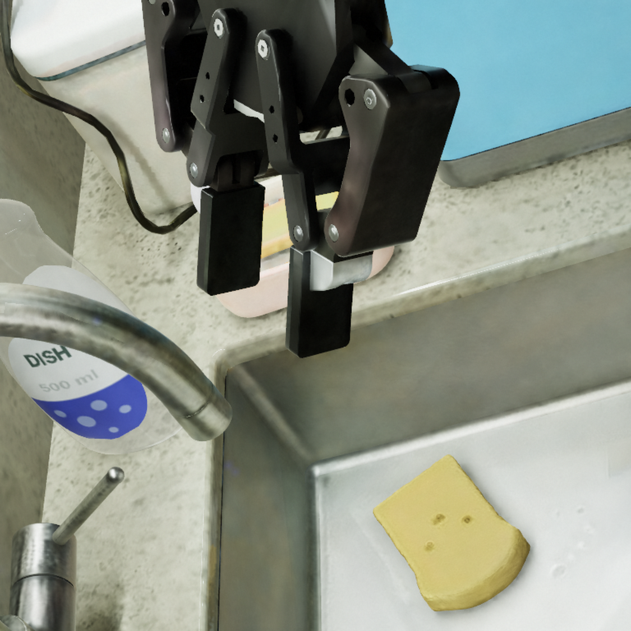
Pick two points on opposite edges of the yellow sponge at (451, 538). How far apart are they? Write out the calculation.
Physical size ≈ 6.8 cm
Edges: (410, 568), (493, 508)
Size in pixels = sqrt((493 - 410)^2 + (568 - 508)^2) = 102 px
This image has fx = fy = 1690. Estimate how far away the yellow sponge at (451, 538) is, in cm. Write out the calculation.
Depth = focal length * physical size / size in pixels = 1690 * 6.8 / 102 = 112.7 cm
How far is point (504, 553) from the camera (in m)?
1.102
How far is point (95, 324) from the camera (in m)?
0.718
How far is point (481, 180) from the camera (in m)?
1.119
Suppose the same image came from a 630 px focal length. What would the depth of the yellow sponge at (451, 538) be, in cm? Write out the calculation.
Depth = focal length * physical size / size in pixels = 630 * 6.8 / 102 = 42.0 cm
